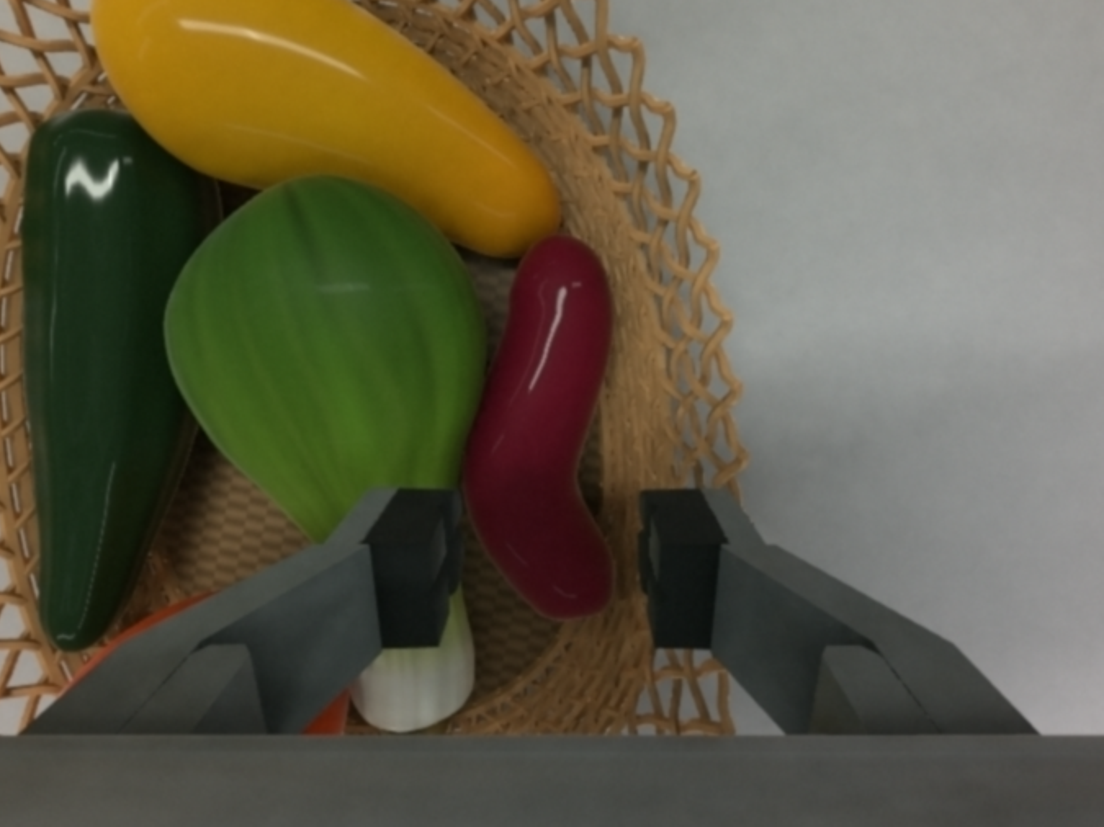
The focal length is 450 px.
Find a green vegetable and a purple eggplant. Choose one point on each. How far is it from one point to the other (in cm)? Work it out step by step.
Green vegetable: at (372, 308), depth: about 10.6 cm
Purple eggplant: at (534, 455), depth: about 13.0 cm
Difference across the image: about 5.4 cm
Depth difference = 13.0 - 10.6 = 2.4 cm
Straight-line distance = sqrt(difference across the image^2 + depth difference^2) = sqrt(5.4^2 + 2.4^2) = 5.9 cm
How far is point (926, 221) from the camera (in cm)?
16.8
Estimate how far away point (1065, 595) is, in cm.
17.2
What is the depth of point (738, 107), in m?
0.168
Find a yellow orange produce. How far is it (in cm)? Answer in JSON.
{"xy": [313, 89], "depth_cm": 11.5}
